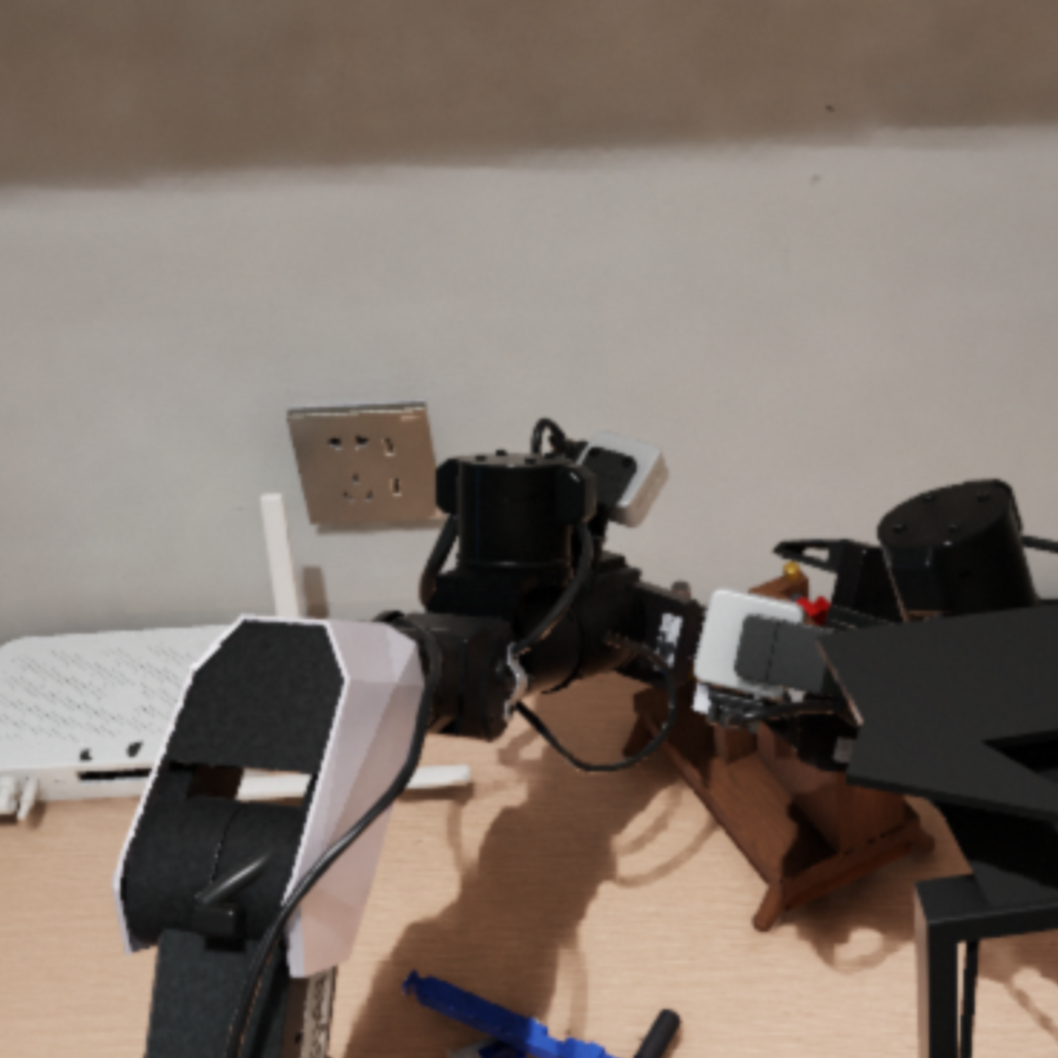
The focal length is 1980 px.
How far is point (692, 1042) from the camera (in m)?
1.060
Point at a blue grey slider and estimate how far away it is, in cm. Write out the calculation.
Pixel: (468, 1056)
Edge pixels: (448, 1055), (523, 1055)
Apparent span = 523 − 448 = 75 px
Real span ≈ 4.1 cm
Distance from the camera = focal length × real span / apparent span = 1980 × 4.1 / 75 = 108.2 cm
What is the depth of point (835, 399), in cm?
121.5
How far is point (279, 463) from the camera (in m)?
1.248
